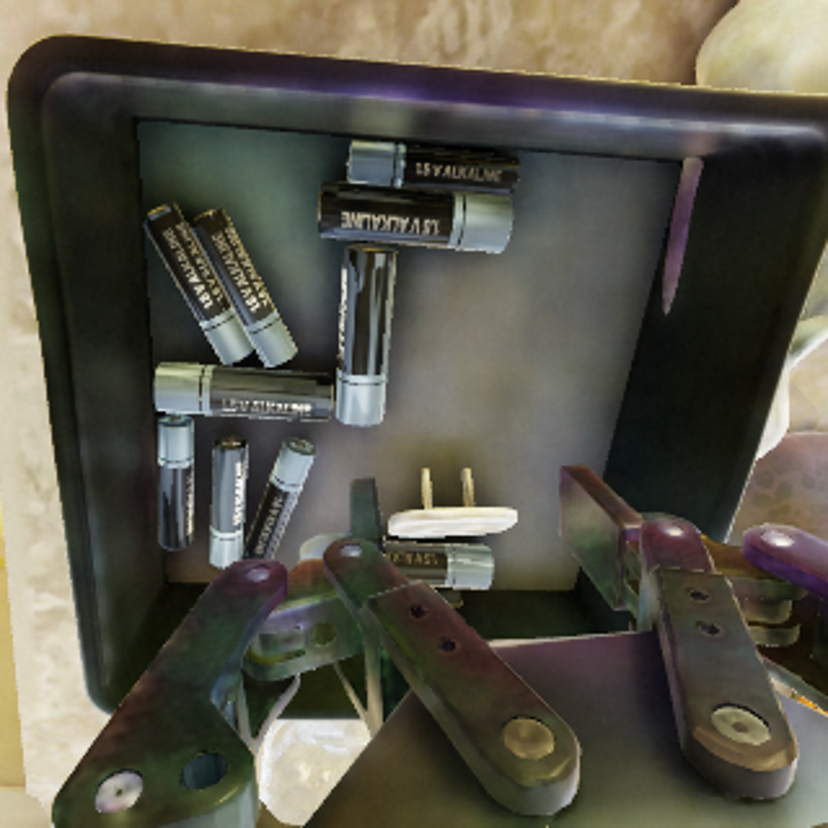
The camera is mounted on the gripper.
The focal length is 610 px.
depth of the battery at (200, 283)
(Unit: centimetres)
16.1
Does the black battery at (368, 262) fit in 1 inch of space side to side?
yes
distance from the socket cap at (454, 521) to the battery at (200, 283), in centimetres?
9.6
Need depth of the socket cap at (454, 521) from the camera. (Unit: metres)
0.175
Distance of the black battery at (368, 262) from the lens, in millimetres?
157
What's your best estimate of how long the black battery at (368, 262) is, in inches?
2.0
